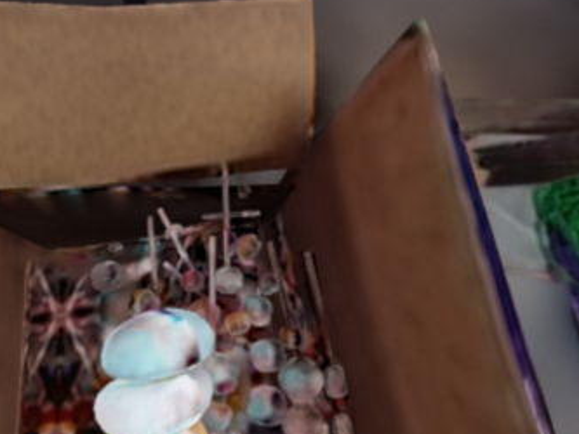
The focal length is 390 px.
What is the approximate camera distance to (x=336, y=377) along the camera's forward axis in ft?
1.05

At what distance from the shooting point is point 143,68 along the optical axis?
250 millimetres

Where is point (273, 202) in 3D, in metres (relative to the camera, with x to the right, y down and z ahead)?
(-0.024, -0.016, 0.382)

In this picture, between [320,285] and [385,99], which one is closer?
[385,99]

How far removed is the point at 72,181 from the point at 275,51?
180 millimetres

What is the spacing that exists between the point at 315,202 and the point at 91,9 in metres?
0.21

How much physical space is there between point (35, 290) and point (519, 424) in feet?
1.11

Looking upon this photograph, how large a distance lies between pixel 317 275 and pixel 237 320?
0.07 meters

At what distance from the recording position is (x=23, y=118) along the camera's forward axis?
22.8cm

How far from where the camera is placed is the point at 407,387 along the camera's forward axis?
22.3 centimetres

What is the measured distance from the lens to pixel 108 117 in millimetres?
256

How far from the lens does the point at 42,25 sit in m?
0.21

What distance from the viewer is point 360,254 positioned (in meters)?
0.25

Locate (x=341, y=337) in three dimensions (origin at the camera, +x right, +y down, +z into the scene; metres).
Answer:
(0.027, 0.084, 0.313)

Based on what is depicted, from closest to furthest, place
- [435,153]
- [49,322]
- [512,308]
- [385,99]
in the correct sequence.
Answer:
[512,308] < [435,153] < [385,99] < [49,322]

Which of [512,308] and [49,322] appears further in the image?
[49,322]

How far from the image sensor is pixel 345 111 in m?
0.26

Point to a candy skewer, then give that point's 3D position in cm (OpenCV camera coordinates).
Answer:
(159, 401), at (-2.6, 3.6, 7.4)
